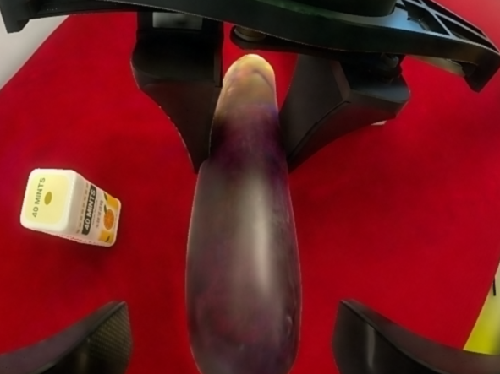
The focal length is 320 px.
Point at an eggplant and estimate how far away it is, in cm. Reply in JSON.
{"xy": [255, 307], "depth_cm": 9.8}
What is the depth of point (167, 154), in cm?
27.3
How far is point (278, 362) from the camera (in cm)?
9.9
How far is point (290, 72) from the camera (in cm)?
28.4
